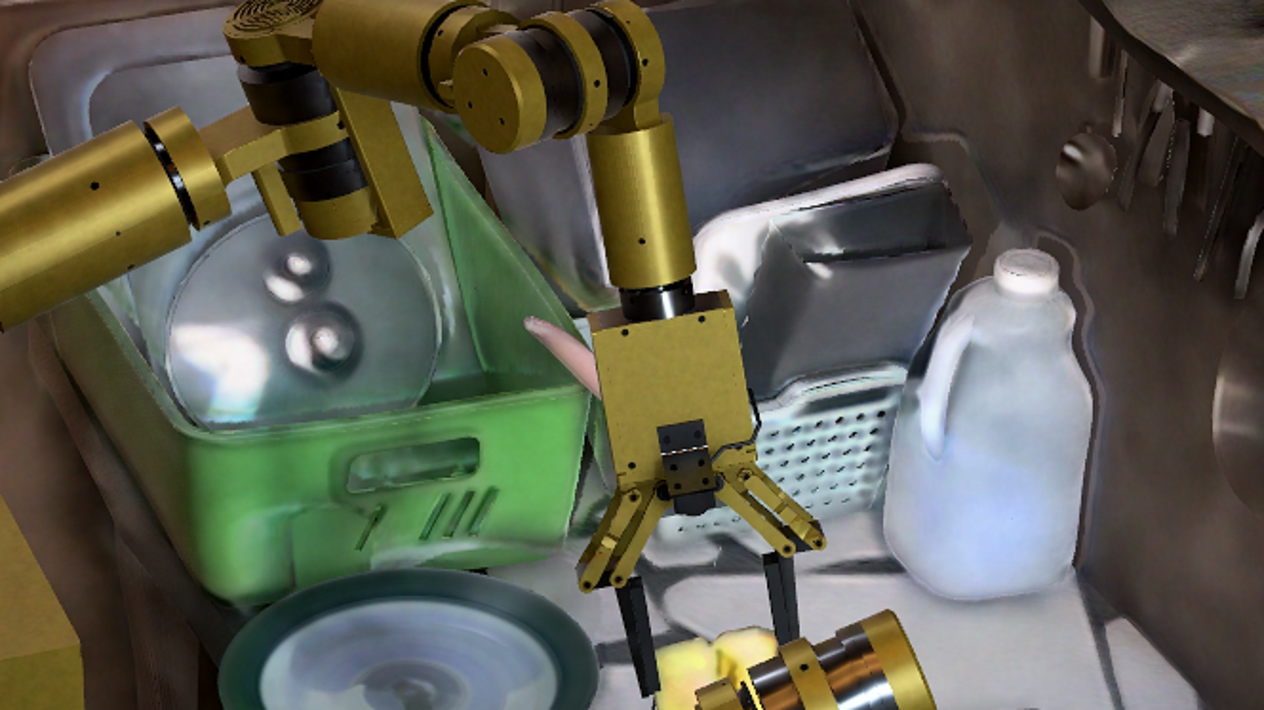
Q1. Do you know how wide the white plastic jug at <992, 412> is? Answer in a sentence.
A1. From the image, the width of the white plastic jug at <992, 412> is estimated at 0.14 metres.

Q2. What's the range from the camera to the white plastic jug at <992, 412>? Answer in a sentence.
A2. The distance from the camera to the white plastic jug at <992, 412> is 2.57 metres.

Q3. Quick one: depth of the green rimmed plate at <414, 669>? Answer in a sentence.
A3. The depth of the green rimmed plate at <414, 669> is 2.54 metres.

